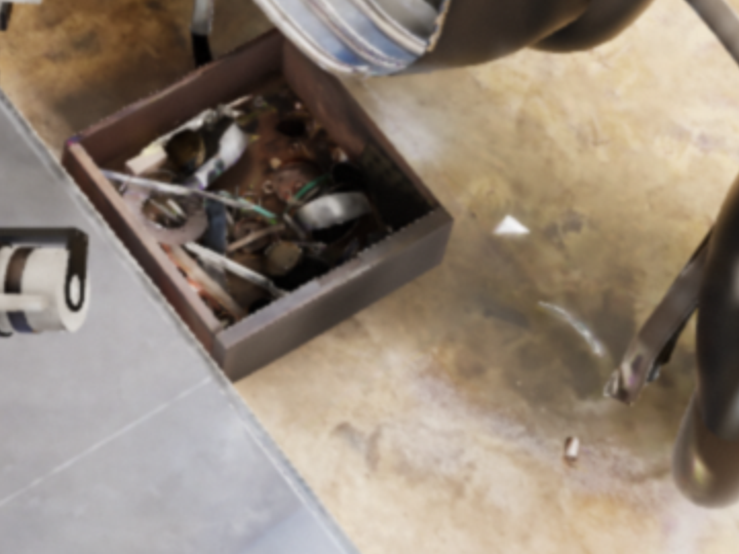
the steel clutch plate at (193,224) range from camera: 4.51 m
the steel clutch plate at (193,224)–the curved metal band at (333,204) distance: 0.15 m
distance from the spot at pixel (274,171) to the spot at pixel (343,107): 0.11 m
measured depth of the curved metal band at (333,204): 4.51 m
depth to the spot at pixel (282,148): 4.59 m
the spot at pixel (343,107) camera depth: 4.55 m
